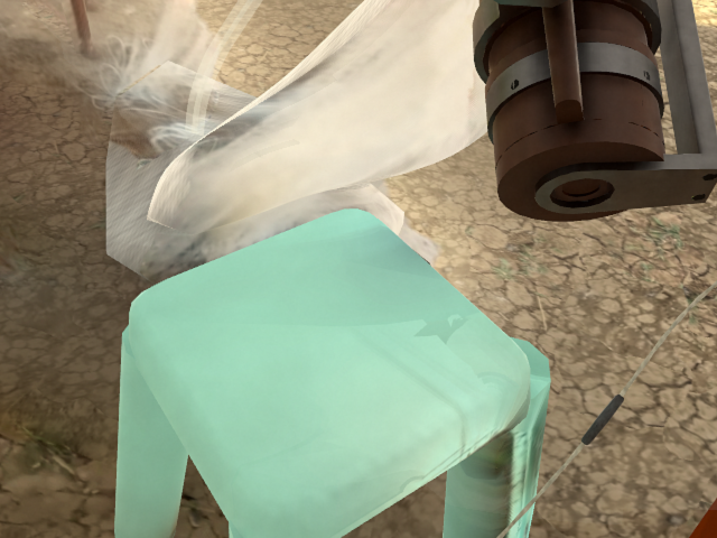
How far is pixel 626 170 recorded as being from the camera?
309 mm

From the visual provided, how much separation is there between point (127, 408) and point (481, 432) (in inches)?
11.49

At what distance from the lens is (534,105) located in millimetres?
312

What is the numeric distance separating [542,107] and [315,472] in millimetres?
286

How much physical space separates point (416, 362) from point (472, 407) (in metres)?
0.051

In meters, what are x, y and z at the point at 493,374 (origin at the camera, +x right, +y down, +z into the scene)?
(0.094, 0.073, 0.576)

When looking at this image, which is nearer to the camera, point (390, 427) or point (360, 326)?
point (390, 427)

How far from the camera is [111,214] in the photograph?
4.012ft

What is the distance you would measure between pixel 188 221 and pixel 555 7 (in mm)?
851

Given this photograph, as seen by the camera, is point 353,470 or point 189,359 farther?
point 189,359

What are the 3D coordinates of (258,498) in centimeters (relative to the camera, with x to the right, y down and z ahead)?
(-6.0, 13.7, 49.4)

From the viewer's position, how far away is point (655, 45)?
348mm

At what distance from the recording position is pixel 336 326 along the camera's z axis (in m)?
0.610

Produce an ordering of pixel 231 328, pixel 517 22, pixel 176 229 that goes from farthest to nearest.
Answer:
pixel 176 229, pixel 231 328, pixel 517 22

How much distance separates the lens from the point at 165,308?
24.37 inches

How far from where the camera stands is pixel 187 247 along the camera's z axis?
1116 mm

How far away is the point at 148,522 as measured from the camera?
0.774 metres
